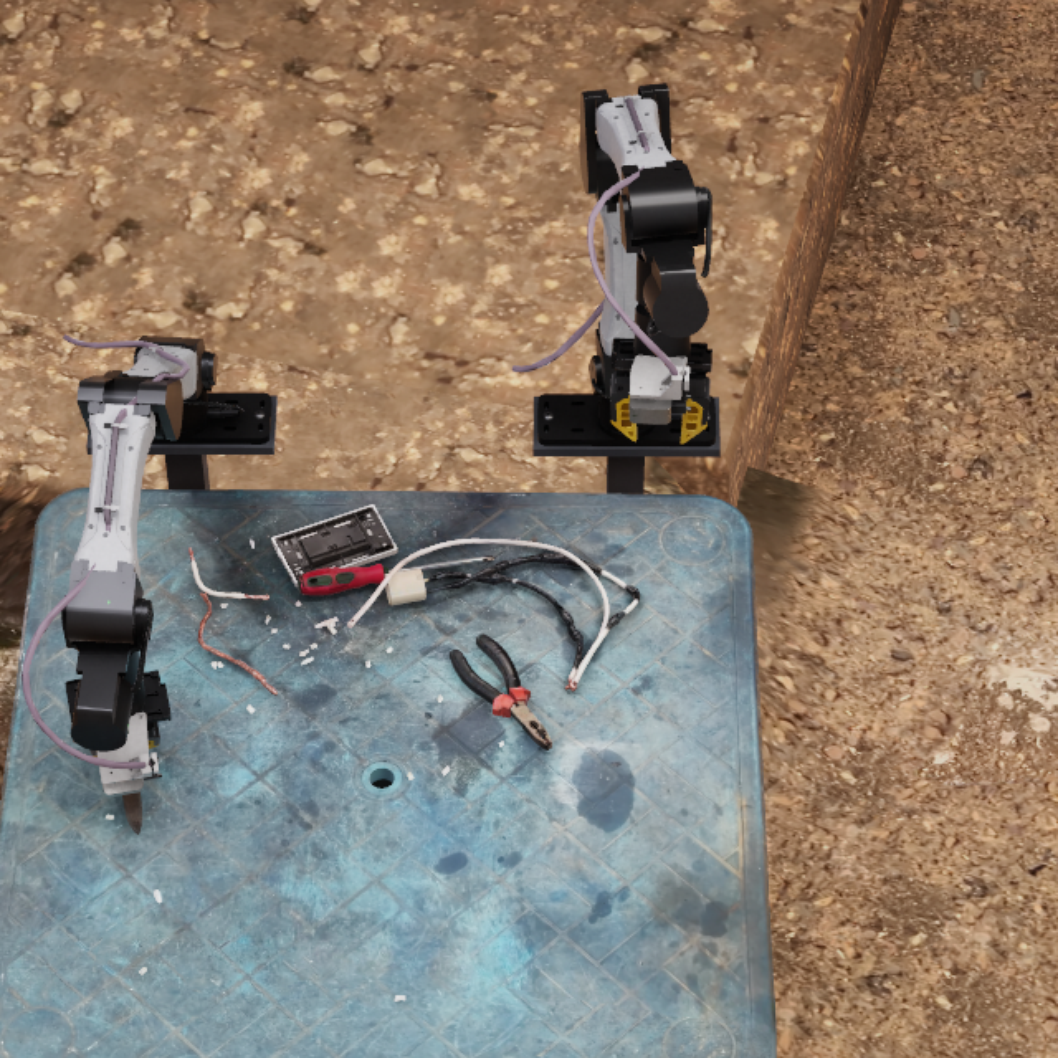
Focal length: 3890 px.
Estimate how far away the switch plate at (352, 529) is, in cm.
439.4
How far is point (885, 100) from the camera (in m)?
5.83
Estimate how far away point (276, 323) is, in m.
5.10
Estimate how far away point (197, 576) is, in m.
4.24
